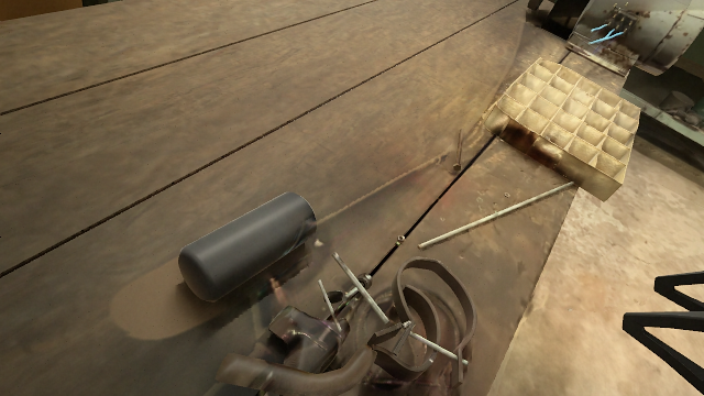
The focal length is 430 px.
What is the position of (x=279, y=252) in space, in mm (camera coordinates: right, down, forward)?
(-64, 49, 385)

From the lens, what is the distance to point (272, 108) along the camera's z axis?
580mm

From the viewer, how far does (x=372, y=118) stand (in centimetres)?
63.1

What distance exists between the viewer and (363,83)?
2.289 feet

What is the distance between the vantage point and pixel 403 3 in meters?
0.985

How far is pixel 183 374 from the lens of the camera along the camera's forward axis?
324 millimetres

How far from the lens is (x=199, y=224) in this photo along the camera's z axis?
0.420m

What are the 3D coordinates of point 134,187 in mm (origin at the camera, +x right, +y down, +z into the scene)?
(-216, -10, 429)

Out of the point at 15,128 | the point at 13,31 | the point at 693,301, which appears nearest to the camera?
the point at 693,301

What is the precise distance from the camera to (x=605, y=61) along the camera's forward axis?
1.085 m

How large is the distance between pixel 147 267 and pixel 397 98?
0.458 m

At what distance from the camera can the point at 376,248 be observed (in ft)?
1.519

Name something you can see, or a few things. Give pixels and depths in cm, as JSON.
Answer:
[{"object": "beige parts tray", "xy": [578, 154], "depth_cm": 69.8}, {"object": "thin metal rod", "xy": [376, 310], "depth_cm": 35.2}]

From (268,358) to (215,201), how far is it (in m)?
0.174

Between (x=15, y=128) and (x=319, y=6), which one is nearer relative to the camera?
(x=15, y=128)

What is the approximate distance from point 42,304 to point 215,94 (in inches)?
12.85

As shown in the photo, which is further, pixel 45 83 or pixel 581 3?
pixel 581 3
